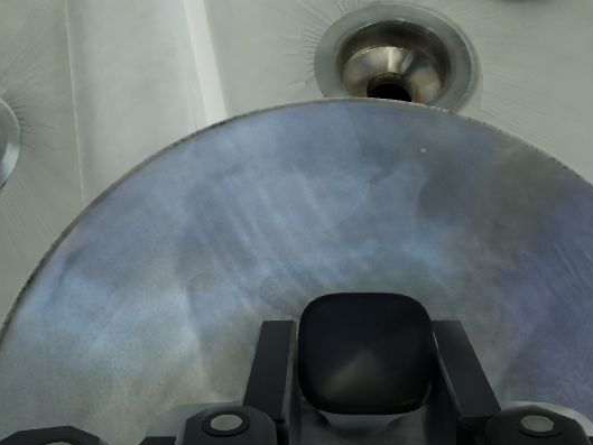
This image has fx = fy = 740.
* **nearest to cam (pixel (377,1)|pixel (127,332)):** pixel (127,332)
* **true distance pixel (248,246) to pixel (487,330) (cm):** 5.2
* **farther item, pixel (248,246) vs pixel (70,79):** pixel (70,79)
* **nearer to lens (pixel (75,195) / pixel (512,359)):** pixel (512,359)
